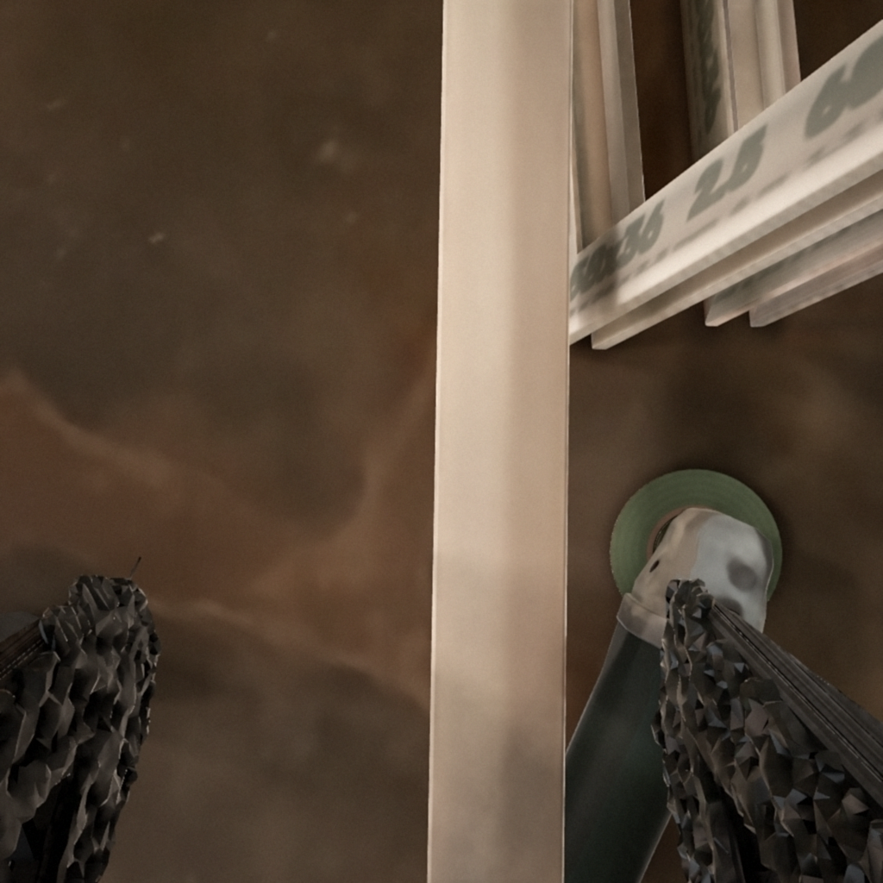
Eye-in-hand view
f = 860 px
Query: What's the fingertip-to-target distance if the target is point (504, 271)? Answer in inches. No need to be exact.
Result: 2 inches
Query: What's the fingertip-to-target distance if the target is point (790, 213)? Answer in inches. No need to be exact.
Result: 12 inches
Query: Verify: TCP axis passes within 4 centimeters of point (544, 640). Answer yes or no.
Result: yes
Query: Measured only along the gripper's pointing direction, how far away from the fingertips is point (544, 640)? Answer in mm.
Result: 6 millimeters
